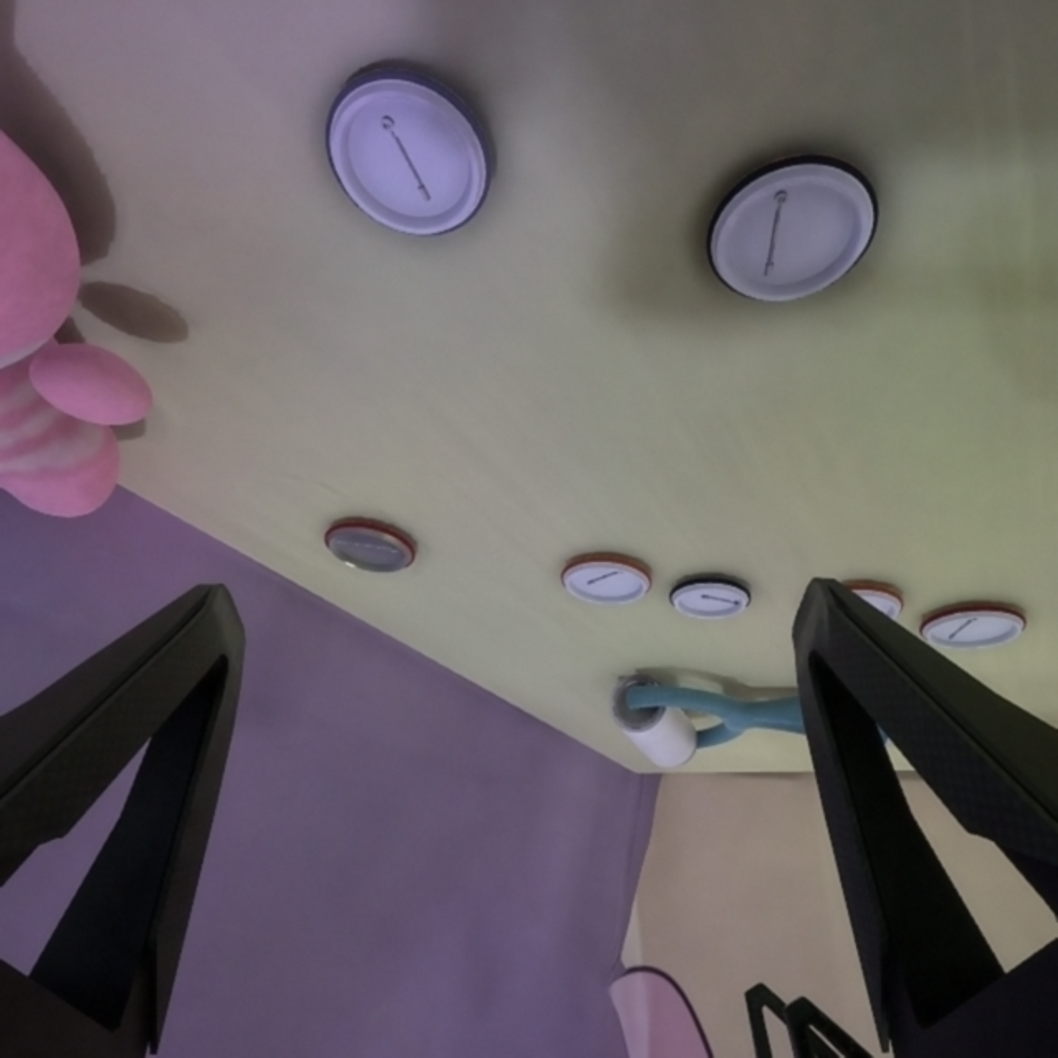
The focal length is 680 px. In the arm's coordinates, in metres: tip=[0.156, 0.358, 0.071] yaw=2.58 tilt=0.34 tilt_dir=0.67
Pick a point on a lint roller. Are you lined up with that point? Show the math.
Lint roller: pixel (660, 736)
Spot straight below the gripper: (580, 167)
Offset right in the picture: about 0.088 m
Offset up in the picture: about -0.407 m
Picture right, in the arm's axes = (cos(yaw), sin(yaw)) = (cos(2.58), sin(2.58)) = (-0.846, 0.533)
Picture up, in the arm's axes = (-sin(yaw), cos(yaw)) = (-0.533, -0.846)
Move = offset right * picture right + offset up * picture up = 0.088 * (-0.846, 0.533) + (-0.407) * (-0.533, -0.846) = (0.142, 0.391) m
Target = tip + move = (0.156, 0.358) + (0.142, 0.391) = (0.298, 0.749) m
Length of the move = sqrt(0.142^2 + 0.391^2) = 0.416 m
Lined up (within 0.02 m)? 0.416 >= 0.02, so no
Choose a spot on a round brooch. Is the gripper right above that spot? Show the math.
Round brooch: pixel (781, 223)
Spot straight below the gripper: (580, 167)
Offset right in the picture: about 0.055 m
Offset up in the picture: about -0.009 m
Picture right, in the arm's axes = (cos(yaw), sin(yaw)) = (cos(2.58), sin(2.58)) = (-0.846, 0.533)
Picture up, in the arm's axes = (-sin(yaw), cos(yaw)) = (-0.533, -0.846)
Move = offset right * picture right + offset up * picture up = 0.055 * (-0.846, 0.533) + (-0.009) * (-0.533, -0.846) = (-0.042, 0.037) m
Target = tip + move = (0.156, 0.358) + (-0.042, 0.037) = (0.114, 0.395) m
Length of the move = sqrt((-0.042)^2 + 0.037^2) = 0.056 m
Lined up (within 0.02 m)? 0.056 >= 0.02, so no
